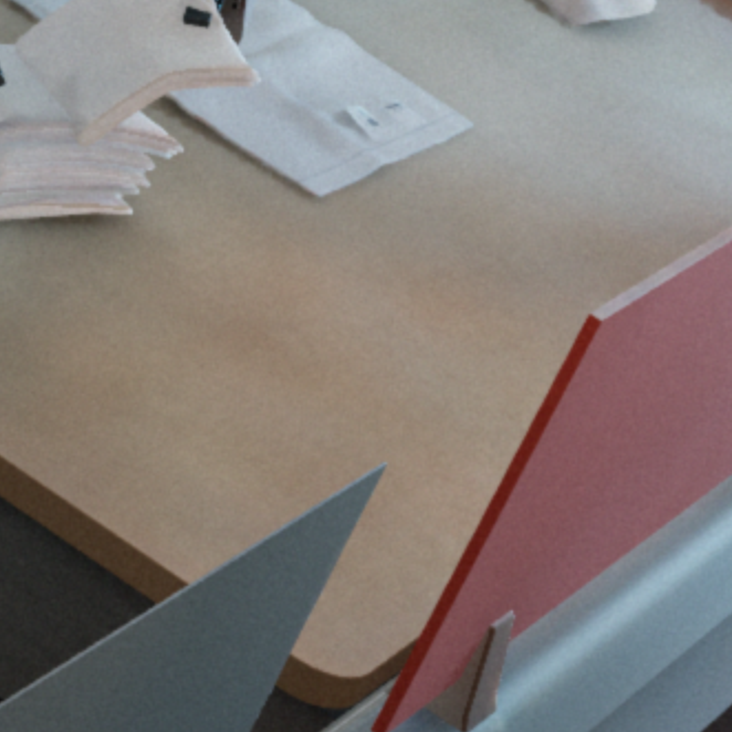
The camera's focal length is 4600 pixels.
### Depth to pixel <405, 354>, please.
About 3.41m.

### Not the pixel distance, the real one: how far is pixel <611, 633> from pixel <405, 354>?
About 0.42m.

### From the camera, how far is the folded white towel located at <82, 56>?
About 3.36m.

### In this photo, does pixel <361, 664> lie less than 1.3m from the point the shot was taken from?
No.

